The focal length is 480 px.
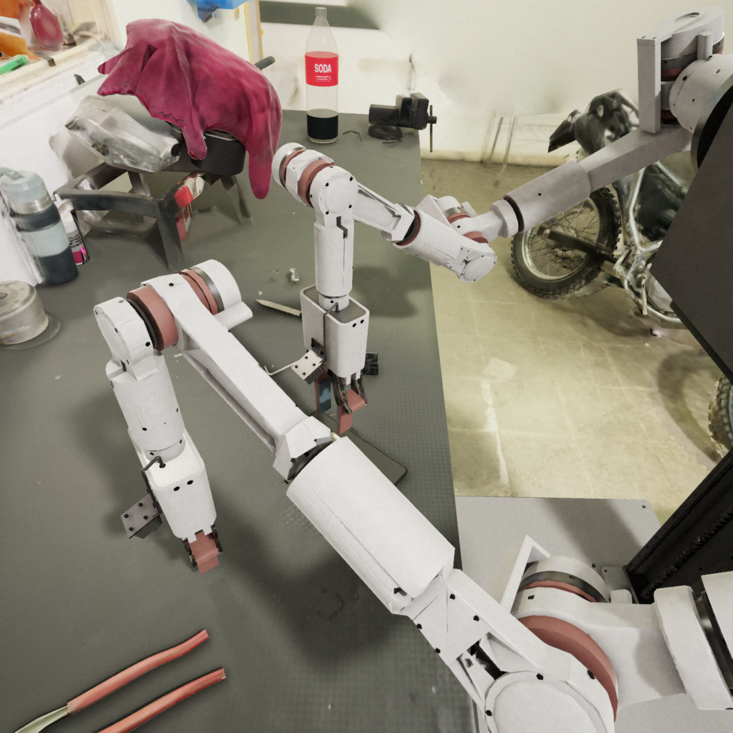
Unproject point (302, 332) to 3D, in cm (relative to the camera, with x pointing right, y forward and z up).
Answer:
(-12.2, 92.2, 6.5)

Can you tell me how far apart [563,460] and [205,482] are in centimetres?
174.5

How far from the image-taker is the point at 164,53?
87.9 cm

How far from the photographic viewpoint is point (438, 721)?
0.479m

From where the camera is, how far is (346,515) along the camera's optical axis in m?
0.277

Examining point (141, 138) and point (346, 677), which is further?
point (141, 138)

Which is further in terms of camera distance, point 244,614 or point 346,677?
point 244,614

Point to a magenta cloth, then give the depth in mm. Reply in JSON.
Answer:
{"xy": [192, 90], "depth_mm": 902}

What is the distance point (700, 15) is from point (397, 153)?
111.0cm

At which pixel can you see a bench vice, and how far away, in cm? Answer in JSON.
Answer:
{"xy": [382, 118], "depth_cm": 175.5}

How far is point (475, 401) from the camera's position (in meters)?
2.098

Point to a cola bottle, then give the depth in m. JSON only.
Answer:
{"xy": [316, 73], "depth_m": 1.554}

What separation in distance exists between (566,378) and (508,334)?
14.55 inches

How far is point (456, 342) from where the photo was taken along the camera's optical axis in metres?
2.388

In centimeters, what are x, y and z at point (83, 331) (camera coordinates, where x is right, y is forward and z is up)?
(-52.2, 89.3, 6.4)

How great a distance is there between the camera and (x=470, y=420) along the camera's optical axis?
79.35 inches

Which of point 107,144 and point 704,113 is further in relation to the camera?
point 107,144

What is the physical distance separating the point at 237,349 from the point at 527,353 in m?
2.202

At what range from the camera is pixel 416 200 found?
138.9 centimetres

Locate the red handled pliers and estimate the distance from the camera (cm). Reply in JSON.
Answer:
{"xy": [169, 654], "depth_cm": 50.1}

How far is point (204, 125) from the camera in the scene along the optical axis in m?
0.941

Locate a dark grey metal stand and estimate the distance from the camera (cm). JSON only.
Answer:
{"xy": [84, 195], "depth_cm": 97.0}
